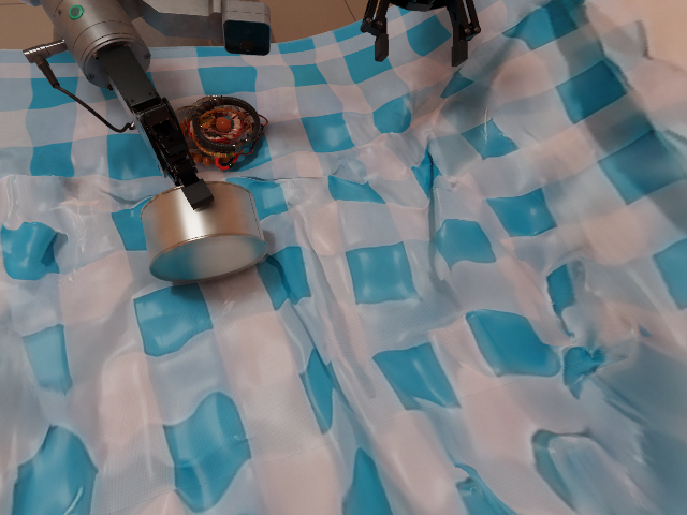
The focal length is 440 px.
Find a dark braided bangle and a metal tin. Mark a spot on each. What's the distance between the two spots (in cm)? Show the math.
Dark braided bangle: pixel (240, 146), depth ≈ 49.0 cm
Metal tin: pixel (221, 233), depth ≈ 34.4 cm
Difference in the image plane ≈ 10.7 cm
Depth difference = 49.0 − 34.4 = 14.6 cm
Straight-line distance = √(difference in the image plane² + depth difference²) = √(10.7² + 14.6²) = 18.1 cm
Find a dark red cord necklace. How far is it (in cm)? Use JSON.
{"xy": [203, 123], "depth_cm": 49.6}
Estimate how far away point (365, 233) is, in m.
0.442
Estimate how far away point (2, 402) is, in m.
0.327
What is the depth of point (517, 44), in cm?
54.2
